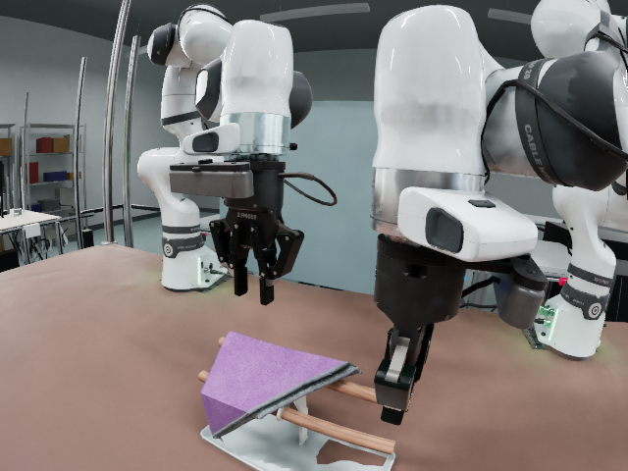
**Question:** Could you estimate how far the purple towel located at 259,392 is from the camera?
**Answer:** Close to 0.299 m.

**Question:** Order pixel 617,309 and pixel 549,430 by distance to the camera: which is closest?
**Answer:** Looks like pixel 549,430.

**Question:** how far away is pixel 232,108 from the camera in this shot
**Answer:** Roughly 0.329 m from the viewpoint.

